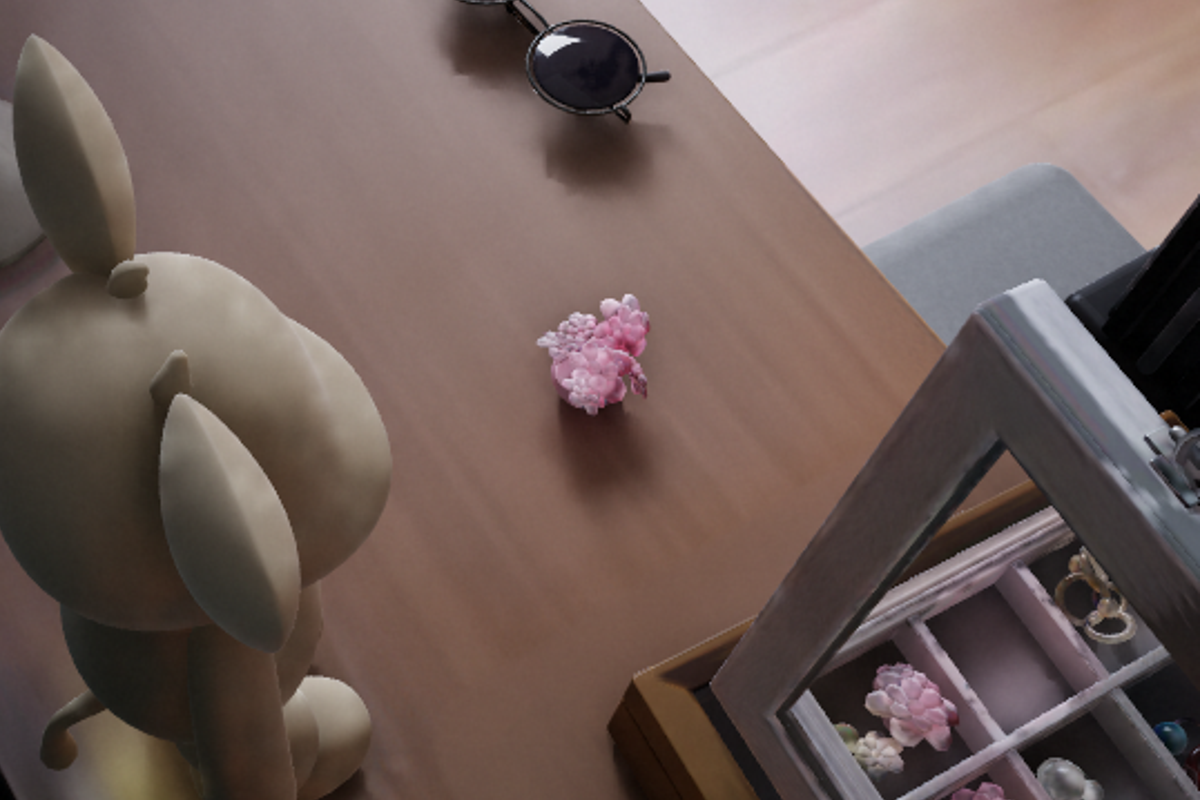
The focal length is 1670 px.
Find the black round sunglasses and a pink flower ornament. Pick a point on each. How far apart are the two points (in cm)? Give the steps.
Black round sunglasses: pixel (583, 54), depth ≈ 71.6 cm
Pink flower ornament: pixel (585, 364), depth ≈ 63.1 cm
Offset across the image ≈ 13.3 cm
Depth offset = 71.6 - 63.1 = 8.5 cm
Total distance = √(offset across the image² + depth offset²) = √(13.3² + 8.5²) = 15.8 cm
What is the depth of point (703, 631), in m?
0.601
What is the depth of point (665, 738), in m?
0.530
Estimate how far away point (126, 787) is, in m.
0.544
